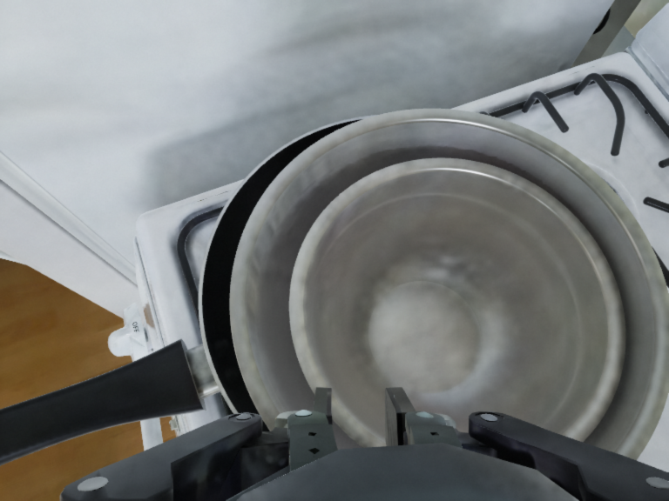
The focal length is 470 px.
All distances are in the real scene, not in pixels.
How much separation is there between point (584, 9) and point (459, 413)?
1.524 ft

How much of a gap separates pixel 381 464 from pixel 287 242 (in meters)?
0.24

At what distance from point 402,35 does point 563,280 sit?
28.0cm

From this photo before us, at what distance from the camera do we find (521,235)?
30.6 centimetres

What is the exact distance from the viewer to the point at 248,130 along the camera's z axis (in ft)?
1.59

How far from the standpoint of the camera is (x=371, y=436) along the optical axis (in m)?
0.23

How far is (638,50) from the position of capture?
0.47 m

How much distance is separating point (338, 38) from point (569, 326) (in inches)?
11.90

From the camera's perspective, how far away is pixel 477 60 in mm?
525

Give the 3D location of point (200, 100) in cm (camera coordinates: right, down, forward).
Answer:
(-12.0, -13.5, 42.2)

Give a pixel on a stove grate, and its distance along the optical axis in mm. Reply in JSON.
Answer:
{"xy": [632, 88], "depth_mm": 458}

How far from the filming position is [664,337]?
0.733 feet

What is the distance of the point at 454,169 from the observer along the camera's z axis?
283 mm

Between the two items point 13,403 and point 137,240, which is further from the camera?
point 13,403

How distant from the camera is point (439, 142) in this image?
11.36 inches

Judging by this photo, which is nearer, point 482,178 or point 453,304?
point 482,178

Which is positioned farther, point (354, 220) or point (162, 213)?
point (162, 213)

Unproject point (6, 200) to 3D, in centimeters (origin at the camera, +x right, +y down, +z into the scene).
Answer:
(-31.3, -4.8, 45.0)

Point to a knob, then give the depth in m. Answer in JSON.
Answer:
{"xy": [136, 344], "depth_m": 0.404}
